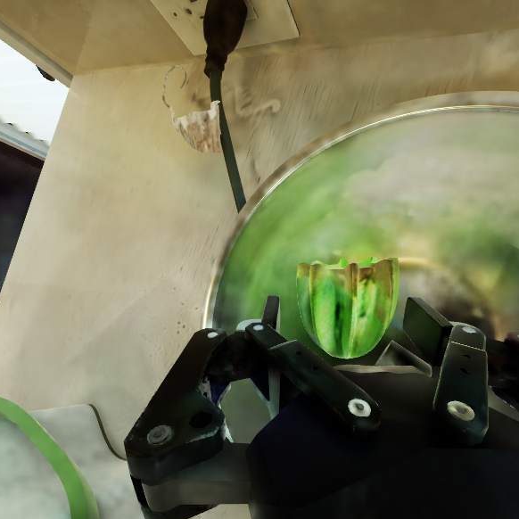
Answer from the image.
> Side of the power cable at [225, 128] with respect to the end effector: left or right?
Left
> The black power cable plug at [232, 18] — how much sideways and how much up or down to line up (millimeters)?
75 millimetres to the left, 185 millimetres up
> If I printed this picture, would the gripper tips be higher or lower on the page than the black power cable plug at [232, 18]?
Lower
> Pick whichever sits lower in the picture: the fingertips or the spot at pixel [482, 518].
The spot at pixel [482, 518]
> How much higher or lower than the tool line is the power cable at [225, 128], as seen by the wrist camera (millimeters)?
110 millimetres up
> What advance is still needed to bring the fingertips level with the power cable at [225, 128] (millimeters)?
78 millimetres
